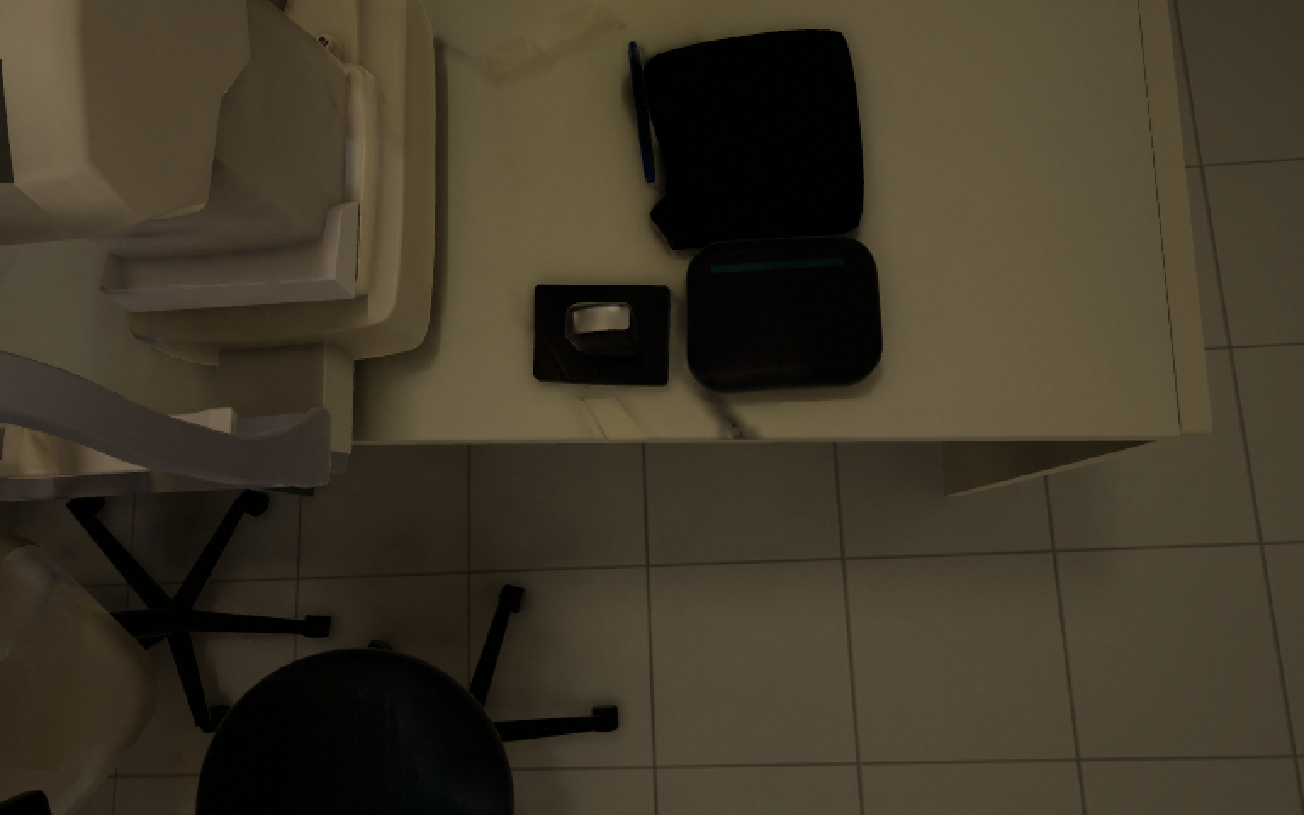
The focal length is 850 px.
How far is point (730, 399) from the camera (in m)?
0.775
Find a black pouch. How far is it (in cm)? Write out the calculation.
Location: (780, 158)
Opposite edges: (659, 146), (860, 128)
Size in the image = √((860 - 659)² + (146 - 128)²) = 202 px
True size ≈ 18.9 cm
Depth = focal length · true size / size in the image = 850 · 18.9 / 202 = 79.5 cm
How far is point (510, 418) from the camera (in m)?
0.790
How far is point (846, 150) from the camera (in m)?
0.780
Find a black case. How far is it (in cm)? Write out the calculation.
Location: (749, 291)
Opposite edges: (685, 319), (880, 309)
Size in the image = √((880 - 685)² + (319 - 309)²) = 195 px
True size ≈ 16.6 cm
Depth = focal length · true size / size in the image = 850 · 16.6 / 195 = 72.4 cm
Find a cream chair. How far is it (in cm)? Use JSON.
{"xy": [68, 690], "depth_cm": 117.1}
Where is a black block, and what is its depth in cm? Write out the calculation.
Location: (617, 326)
Opposite edges: (565, 329), (637, 329)
Size in the image = 637 - 565 = 72 px
True size ≈ 6.3 cm
Depth = focal length · true size / size in the image = 850 · 6.3 / 72 = 74.4 cm
